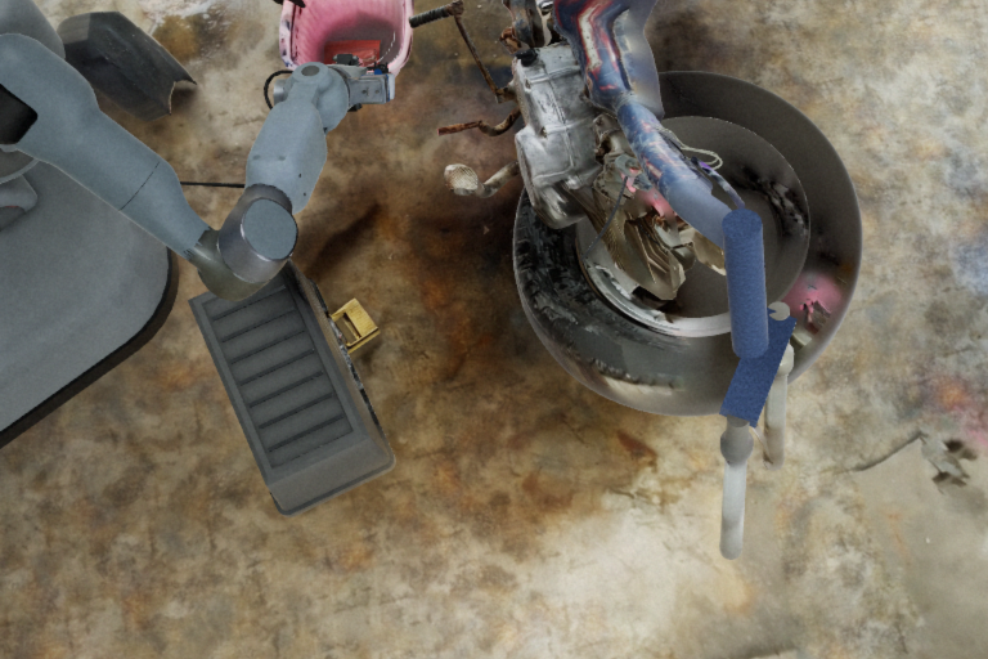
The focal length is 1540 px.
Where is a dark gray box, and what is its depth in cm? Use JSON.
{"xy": [291, 358], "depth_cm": 235.5}
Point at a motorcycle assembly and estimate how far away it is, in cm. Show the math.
Position in the image: (557, 93)
Edges: (519, 168), (657, 2)
Apparent size = √((657 - 519)² + (168 - 2)²) = 216 px
Physical size ≈ 32.0 cm
Depth = focal length × physical size / apparent size = 1540 × 32.0 / 216 = 228.1 cm
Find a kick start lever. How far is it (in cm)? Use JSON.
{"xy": [423, 17], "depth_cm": 232.7}
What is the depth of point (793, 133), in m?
2.499
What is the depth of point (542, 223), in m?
2.441
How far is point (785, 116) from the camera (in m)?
2.507
